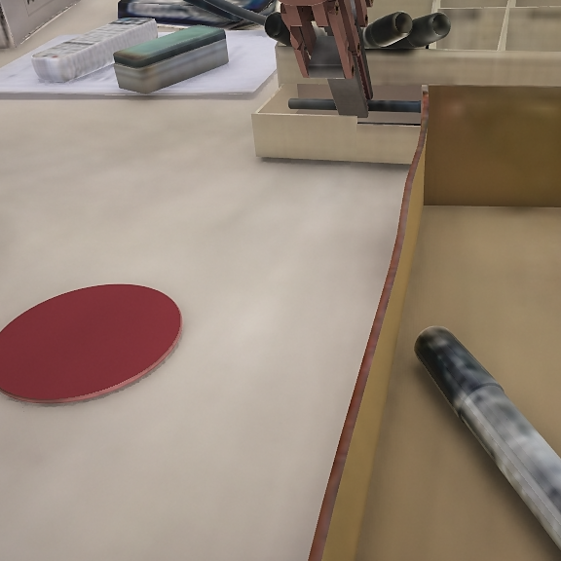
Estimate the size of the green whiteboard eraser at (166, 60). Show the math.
Physical size ≈ 11.1 cm
Opposite edges: (116, 77), (226, 41)
Size in the image = √((226 − 116)² + (77 − 41)²) = 116 px
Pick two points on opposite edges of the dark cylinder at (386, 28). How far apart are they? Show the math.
Physical size ≈ 1.9 cm
Opposite edges: (382, 16), (391, 43)
Size in the image = √((391 − 382)² + (43 − 16)²) = 28 px
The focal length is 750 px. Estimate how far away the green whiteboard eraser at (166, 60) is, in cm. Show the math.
Depth = focal length × physical size ÷ size in the image = 750 × 11.1 ÷ 116 = 71.8 cm
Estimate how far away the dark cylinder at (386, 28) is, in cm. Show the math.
Depth = focal length × physical size ÷ size in the image = 750 × 1.9 ÷ 28 = 50.9 cm
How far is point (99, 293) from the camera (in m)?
0.39
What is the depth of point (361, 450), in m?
0.22
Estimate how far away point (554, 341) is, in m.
0.33
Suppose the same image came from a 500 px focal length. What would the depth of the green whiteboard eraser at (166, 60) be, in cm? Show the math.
Depth = focal length × physical size ÷ size in the image = 500 × 11.1 ÷ 116 = 47.8 cm
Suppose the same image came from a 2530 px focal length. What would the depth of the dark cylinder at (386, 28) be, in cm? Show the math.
Depth = focal length × physical size ÷ size in the image = 2530 × 1.9 ÷ 28 = 171.7 cm
